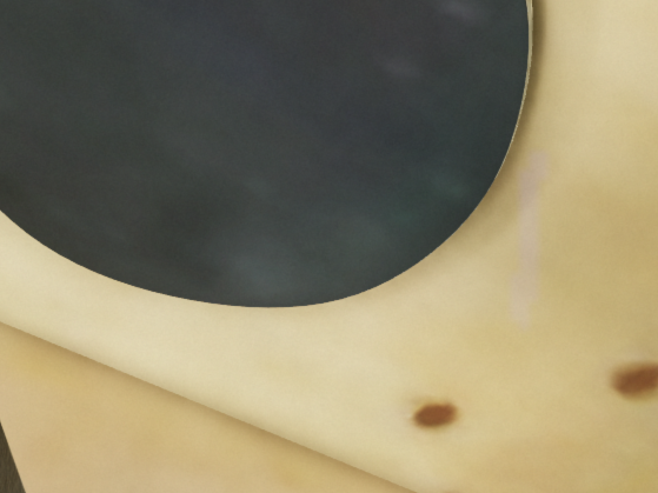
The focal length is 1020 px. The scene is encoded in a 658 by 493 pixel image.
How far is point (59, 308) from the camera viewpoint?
338 millimetres

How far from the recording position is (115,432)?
34.2cm

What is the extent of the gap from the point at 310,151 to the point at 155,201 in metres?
0.049

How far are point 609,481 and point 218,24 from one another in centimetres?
23.1

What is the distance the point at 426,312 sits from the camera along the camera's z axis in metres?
0.318

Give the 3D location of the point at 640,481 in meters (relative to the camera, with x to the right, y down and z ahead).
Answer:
(0.113, 0.085, 0.368)

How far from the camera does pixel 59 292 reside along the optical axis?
33.2 centimetres

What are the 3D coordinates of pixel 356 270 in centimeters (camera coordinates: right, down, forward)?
(0.8, 0.7, 29.2)

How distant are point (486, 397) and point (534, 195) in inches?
3.60

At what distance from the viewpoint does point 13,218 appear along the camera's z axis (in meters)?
0.294

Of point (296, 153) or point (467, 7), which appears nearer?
point (467, 7)

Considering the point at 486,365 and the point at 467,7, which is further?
the point at 486,365

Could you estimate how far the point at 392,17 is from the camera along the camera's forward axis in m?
0.228

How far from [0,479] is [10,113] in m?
0.196

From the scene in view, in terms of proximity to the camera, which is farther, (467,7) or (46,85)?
(46,85)

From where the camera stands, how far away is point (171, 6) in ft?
0.767

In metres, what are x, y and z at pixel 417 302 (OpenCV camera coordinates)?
(0.027, 0.017, 0.316)

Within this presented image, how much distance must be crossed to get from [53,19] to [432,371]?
0.551ft

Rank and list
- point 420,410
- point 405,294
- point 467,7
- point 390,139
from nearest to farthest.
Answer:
point 467,7 < point 390,139 < point 405,294 < point 420,410

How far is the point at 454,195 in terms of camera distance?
0.266 m

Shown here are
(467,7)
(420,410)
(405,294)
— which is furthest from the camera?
(420,410)

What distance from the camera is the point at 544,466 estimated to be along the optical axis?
1.209 ft

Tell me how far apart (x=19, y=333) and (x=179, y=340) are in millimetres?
54
